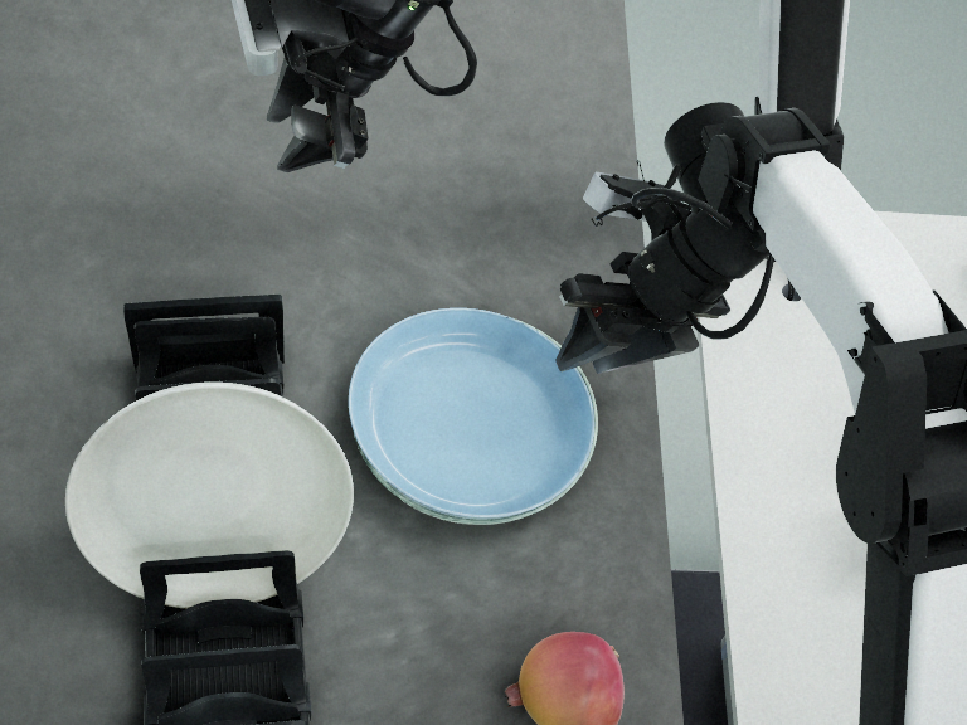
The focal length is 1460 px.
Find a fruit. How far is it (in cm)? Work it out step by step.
Position in the image: (577, 689)
Edge pixels: (520, 678), (623, 678)
Size in the image = 623 - 520 = 103 px
Actual size: about 7.2 cm
Depth = focal length * actual size / size in the image = 1460 * 7.2 / 103 = 102.1 cm
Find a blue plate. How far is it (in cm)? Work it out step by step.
Position in the image: (480, 384)
Edge pixels: (349, 414), (593, 414)
Size in the image = 593 - 349 = 244 px
Actual size: about 19.7 cm
Depth = focal length * actual size / size in the image = 1460 * 19.7 / 244 = 117.9 cm
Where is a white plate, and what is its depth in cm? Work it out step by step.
Position in the image: (263, 467)
Edge pixels: (65, 501), (350, 473)
Size in the image = sqrt((350 - 65)^2 + (501 - 473)^2) = 286 px
Actual size: about 19.7 cm
Depth = focal length * actual size / size in the image = 1460 * 19.7 / 286 = 100.6 cm
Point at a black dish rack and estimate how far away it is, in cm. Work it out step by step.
Position in the image: (261, 672)
Edge pixels: (146, 644), (303, 637)
Size in the image = sqrt((303 - 146)^2 + (644 - 637)^2) = 157 px
Actual size: about 11.1 cm
Depth = focal length * actual size / size in the image = 1460 * 11.1 / 157 = 103.2 cm
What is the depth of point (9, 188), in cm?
127.8
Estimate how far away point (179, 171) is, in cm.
130.6
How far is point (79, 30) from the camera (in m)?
1.39
